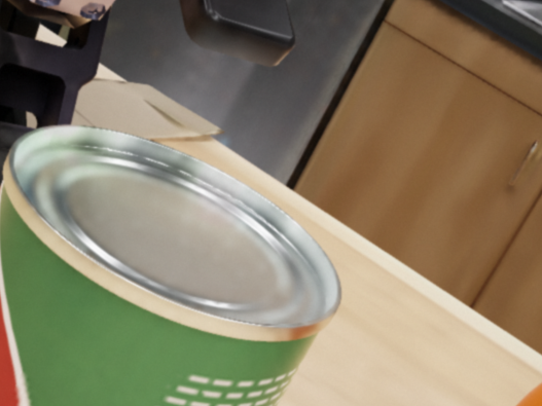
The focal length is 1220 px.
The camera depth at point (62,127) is 9 inches.
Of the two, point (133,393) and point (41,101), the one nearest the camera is point (133,393).
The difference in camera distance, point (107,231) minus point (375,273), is -10 inches.
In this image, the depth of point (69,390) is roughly 8 inches.
